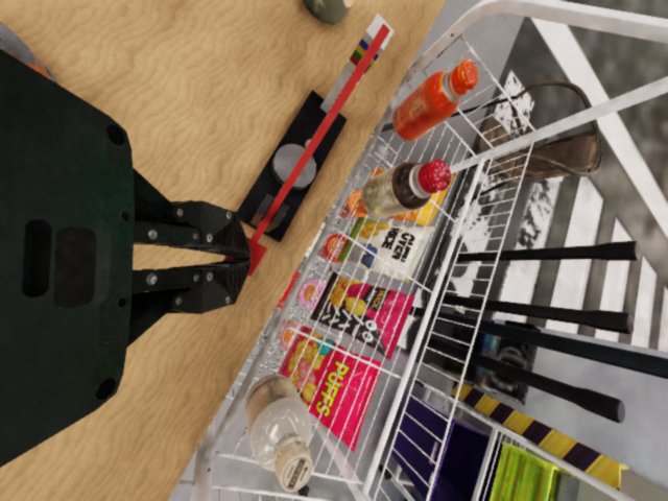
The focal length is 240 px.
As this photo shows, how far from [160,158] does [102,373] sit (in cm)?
21.7

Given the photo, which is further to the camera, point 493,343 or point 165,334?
point 493,343

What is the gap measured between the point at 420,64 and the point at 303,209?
369 mm

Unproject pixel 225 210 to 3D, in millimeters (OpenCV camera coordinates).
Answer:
(-68, -25, 148)

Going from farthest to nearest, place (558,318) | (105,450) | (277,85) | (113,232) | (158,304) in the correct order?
1. (558,318)
2. (277,85)
3. (105,450)
4. (158,304)
5. (113,232)

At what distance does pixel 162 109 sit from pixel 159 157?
1.80 inches

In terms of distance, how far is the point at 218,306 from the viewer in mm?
141

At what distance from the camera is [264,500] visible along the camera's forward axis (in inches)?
43.14

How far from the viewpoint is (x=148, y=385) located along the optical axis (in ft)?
0.67

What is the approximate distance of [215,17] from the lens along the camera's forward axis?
0.794ft

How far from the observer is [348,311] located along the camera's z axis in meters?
0.54

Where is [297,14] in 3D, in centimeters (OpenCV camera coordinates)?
(-4.3, -28.1, 28.1)

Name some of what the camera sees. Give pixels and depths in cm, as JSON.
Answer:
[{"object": "clear bottle", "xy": [287, 415], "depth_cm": 23.4}, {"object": "white wire rack", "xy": [567, 9], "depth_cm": 29.1}]

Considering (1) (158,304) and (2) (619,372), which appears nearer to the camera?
(1) (158,304)

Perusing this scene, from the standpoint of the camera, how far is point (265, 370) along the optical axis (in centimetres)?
112.5

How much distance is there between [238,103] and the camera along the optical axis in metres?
0.25

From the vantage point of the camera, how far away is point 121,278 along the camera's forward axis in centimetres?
6.8

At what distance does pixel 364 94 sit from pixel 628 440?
1836 mm
